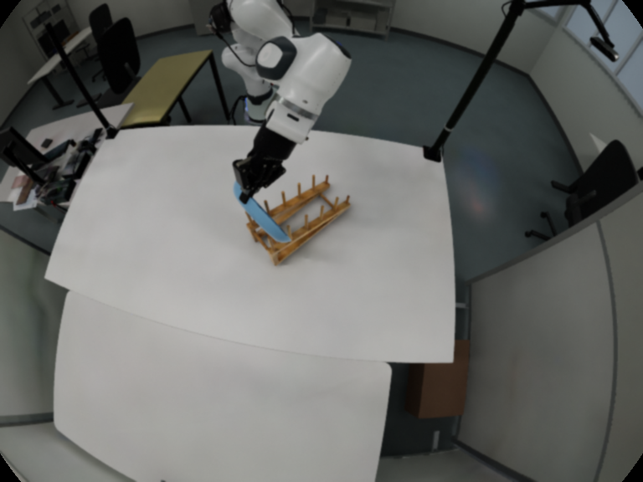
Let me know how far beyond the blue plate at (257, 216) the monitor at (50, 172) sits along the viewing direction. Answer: About 14.3 in.
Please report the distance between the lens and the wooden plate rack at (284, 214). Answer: I'd estimate 32.3 in.
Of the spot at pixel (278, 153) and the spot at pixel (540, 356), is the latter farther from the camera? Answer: Yes.
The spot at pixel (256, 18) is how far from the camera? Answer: About 17.2 in.
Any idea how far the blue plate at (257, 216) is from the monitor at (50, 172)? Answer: About 58.0 in, straight-line.
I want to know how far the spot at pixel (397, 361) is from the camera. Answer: 26.7 in from the camera.
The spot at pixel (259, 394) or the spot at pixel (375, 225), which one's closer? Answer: The spot at pixel (259, 394), it seems.
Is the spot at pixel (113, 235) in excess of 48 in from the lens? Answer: No.
